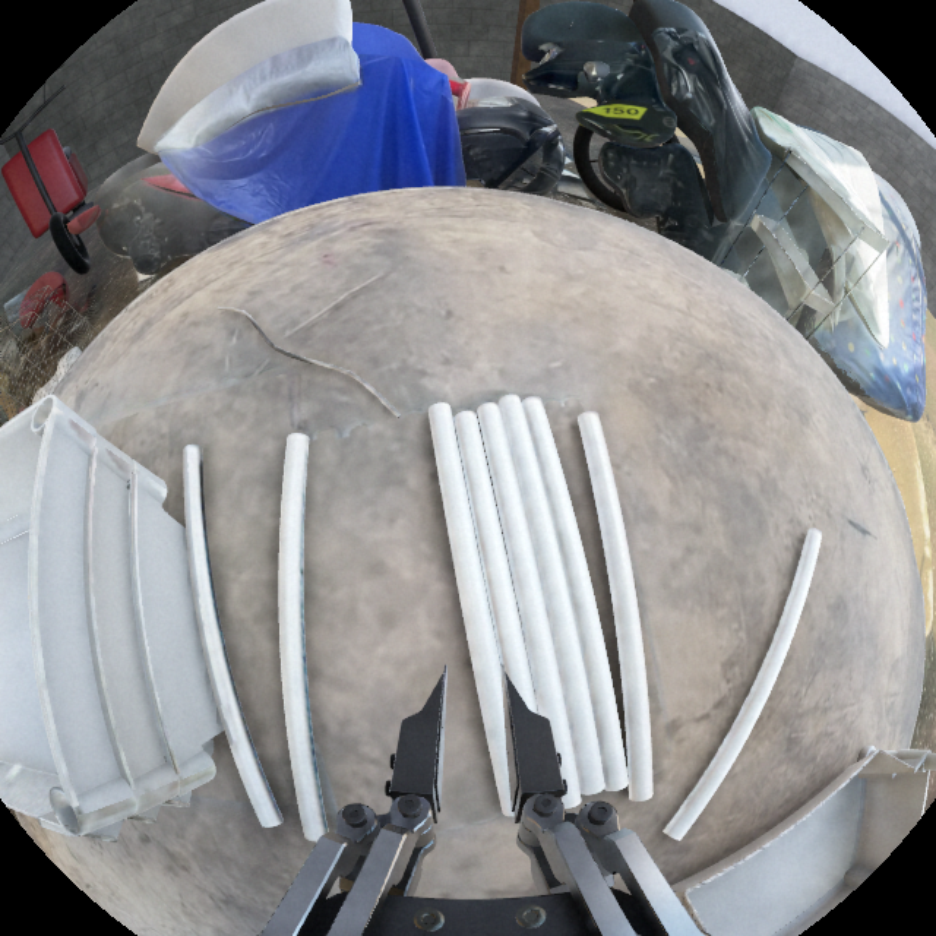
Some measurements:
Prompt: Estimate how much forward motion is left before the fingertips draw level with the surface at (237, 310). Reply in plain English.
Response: Close to 7.5 inches.

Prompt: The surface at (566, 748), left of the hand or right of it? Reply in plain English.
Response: Hmm, right.

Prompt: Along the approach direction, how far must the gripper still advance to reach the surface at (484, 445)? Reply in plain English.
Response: Around 4.7 inches forward.

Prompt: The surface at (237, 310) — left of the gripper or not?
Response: yes

